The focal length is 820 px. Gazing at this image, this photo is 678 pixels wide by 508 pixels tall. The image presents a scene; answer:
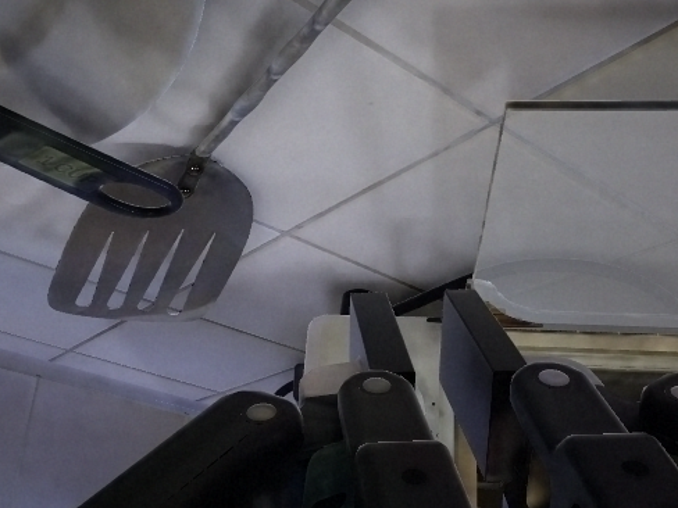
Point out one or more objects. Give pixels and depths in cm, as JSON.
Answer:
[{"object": "fish slice", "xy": [202, 208], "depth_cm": 30.7}]

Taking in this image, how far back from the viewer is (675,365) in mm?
350

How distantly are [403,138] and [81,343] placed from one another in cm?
29.0

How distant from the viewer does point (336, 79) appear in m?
0.25

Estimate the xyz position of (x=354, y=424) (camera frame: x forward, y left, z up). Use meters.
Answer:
(0.116, -0.002, -0.024)

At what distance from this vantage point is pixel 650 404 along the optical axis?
0.12 metres

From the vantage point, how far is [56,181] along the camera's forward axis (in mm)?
226

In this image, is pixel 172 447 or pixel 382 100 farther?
pixel 382 100

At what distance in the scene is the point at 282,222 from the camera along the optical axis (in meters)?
0.34

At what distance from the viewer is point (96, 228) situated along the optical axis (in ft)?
0.98

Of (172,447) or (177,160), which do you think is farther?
(177,160)

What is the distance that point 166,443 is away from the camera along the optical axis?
111 mm

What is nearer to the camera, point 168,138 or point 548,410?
point 548,410

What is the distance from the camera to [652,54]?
0.770ft

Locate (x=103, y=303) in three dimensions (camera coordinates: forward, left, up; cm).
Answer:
(33.1, 9.6, -2.0)

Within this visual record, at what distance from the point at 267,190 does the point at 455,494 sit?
0.750 feet

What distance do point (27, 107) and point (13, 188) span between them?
9.4 cm
